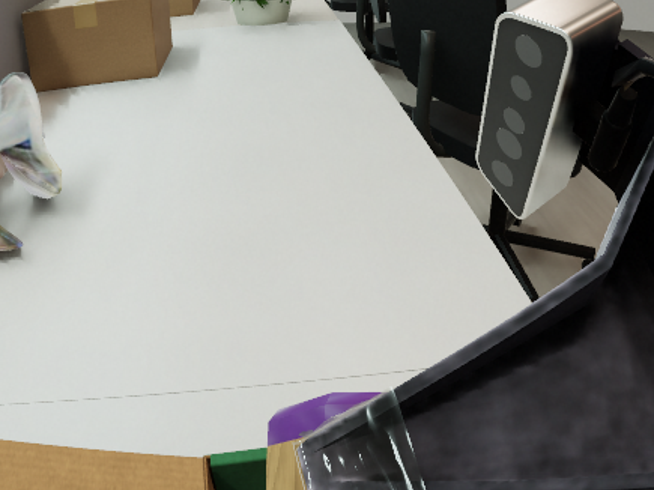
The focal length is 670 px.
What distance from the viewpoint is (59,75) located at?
1.23m

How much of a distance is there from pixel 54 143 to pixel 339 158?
0.45m

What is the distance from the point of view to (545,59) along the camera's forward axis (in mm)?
148

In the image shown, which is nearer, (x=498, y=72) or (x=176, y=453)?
(x=498, y=72)

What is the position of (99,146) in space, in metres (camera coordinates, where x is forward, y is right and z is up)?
(0.938, -0.333, 0.147)

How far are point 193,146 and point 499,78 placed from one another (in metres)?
0.79

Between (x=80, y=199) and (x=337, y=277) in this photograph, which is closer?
(x=337, y=277)

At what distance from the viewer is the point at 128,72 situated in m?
1.24

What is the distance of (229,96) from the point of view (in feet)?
3.66

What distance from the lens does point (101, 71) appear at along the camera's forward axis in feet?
4.05

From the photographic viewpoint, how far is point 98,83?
1.25m

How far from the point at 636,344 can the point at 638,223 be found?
0.02 meters

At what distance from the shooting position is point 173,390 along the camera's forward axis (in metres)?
0.48

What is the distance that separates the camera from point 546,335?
112 millimetres

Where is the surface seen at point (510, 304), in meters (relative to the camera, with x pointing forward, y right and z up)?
(0.565, 0.160, -0.051)

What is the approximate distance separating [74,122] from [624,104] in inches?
40.91
